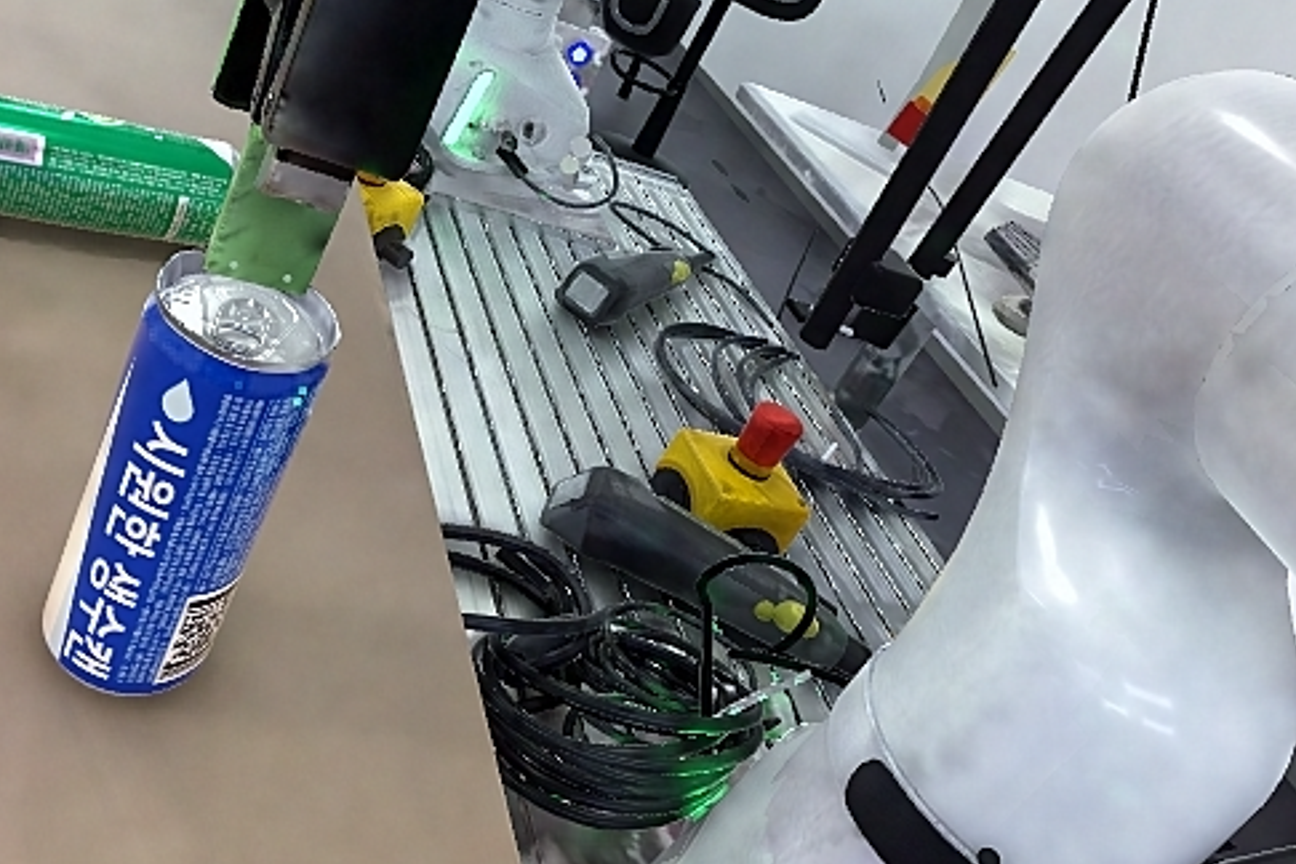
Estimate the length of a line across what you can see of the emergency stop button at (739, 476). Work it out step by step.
Actual span ≈ 8.9 cm
Edges: (712, 524), (782, 405)
Apparent span = √((782 - 712)² + (524 - 405)²) = 138 px
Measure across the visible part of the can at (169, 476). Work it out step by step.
Actual span ≈ 5.0 cm
Edges: (98, 450), (269, 512)
Apparent span = √((269 - 98)² + (512 - 450)²) = 182 px
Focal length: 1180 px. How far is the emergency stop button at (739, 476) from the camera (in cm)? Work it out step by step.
Distance from the camera = focal length × actual span / apparent span = 1180 × 8.9 / 138 = 76.1 cm
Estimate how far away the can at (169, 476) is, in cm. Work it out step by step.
Distance from the camera = focal length × actual span / apparent span = 1180 × 5.0 / 182 = 32.4 cm
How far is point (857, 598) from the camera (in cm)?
79.9
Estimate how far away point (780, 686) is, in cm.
55.9
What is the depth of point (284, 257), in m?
0.254
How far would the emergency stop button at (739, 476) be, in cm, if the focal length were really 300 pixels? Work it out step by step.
Distance from the camera = focal length × actual span / apparent span = 300 × 8.9 / 138 = 19.3 cm
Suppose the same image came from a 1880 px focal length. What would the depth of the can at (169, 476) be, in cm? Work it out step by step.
Distance from the camera = focal length × actual span / apparent span = 1880 × 5.0 / 182 = 51.6 cm
